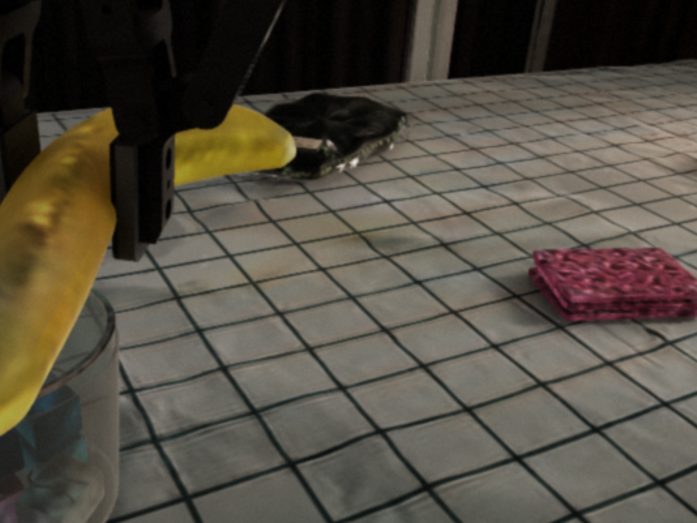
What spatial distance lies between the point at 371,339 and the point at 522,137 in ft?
1.33

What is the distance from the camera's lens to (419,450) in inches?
13.92

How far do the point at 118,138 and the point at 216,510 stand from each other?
0.17 meters

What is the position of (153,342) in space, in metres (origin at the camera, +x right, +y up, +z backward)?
(-0.104, -0.043, -0.414)

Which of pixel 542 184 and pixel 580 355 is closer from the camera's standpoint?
pixel 580 355

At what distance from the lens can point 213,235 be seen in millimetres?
530

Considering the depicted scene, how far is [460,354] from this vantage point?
42.4 cm

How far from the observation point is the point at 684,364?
432 mm

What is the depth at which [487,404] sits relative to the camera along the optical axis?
38.7cm

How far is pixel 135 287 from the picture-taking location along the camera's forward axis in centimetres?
46.1

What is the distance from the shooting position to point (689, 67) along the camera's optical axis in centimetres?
110.0

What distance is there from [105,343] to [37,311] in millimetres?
108

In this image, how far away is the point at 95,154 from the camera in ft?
0.74

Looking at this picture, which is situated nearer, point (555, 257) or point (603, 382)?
point (603, 382)

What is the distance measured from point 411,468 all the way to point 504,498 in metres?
0.04

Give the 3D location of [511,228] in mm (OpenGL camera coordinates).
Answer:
(119, 24, -575)

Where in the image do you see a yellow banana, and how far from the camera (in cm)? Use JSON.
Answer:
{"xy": [3, 365], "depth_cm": 15.0}

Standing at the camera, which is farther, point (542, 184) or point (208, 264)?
point (542, 184)
